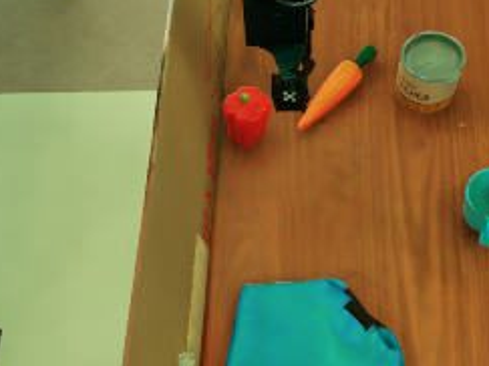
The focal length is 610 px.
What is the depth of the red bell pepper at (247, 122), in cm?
62.0
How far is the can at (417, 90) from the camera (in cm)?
64.3
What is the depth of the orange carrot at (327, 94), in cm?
67.2
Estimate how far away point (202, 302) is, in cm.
59.4
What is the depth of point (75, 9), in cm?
173.9
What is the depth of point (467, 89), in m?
0.658
